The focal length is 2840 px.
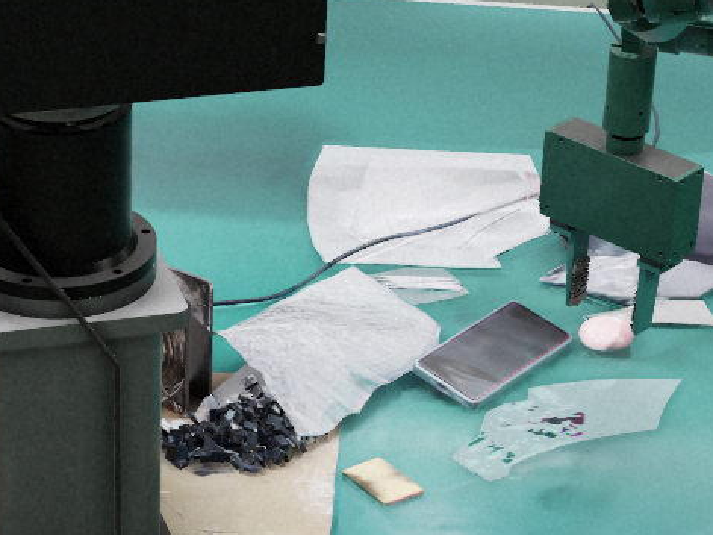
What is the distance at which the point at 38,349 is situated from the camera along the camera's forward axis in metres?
1.897

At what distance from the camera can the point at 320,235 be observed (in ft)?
9.348

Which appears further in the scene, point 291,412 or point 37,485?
point 291,412

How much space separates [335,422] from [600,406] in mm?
245

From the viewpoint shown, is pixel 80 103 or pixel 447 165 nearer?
pixel 80 103

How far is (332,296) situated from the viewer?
2.713m

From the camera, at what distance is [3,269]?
189.4cm

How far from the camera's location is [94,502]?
6.456 feet

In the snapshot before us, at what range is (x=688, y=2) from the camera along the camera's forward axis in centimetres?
223.2

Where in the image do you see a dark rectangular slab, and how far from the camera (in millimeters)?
(462, 366), 2621 millimeters

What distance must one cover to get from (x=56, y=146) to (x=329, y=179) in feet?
3.736

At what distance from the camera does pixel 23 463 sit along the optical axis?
1.936m

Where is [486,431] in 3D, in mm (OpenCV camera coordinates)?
(117, 147, 2552)

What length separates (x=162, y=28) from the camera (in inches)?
70.48

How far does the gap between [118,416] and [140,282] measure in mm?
91

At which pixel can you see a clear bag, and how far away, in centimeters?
[579, 403], 258.3 centimeters

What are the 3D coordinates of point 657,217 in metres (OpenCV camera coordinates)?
(0.273, -0.045, 2.582)

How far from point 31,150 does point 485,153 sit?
1.238 m

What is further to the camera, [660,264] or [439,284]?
[439,284]
